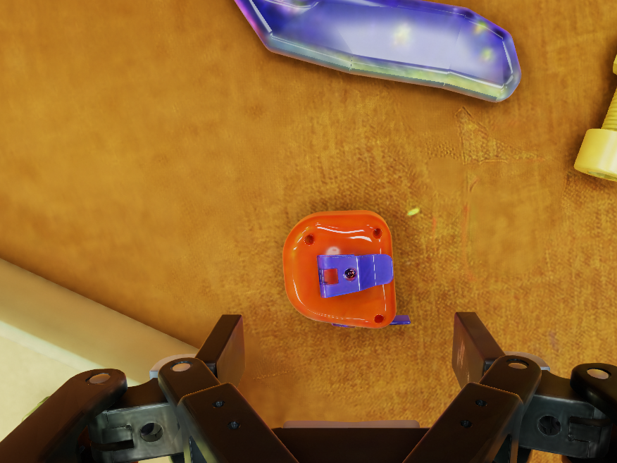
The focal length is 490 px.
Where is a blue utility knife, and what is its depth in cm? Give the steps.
Position in the image: (410, 43)
Endpoints: (236, 4), (518, 60)
Size in pixels = sqrt((518 - 236)**2 + (60 - 4)**2) = 288 px
True size ~ 12.8 cm
Depth = focal length * true size / size in pixels = 490 * 12.8 / 288 = 21.8 cm
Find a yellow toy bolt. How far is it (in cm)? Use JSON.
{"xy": [605, 152], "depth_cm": 22.2}
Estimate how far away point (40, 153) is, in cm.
25.1
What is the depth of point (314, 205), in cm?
25.4
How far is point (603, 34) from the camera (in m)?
0.236
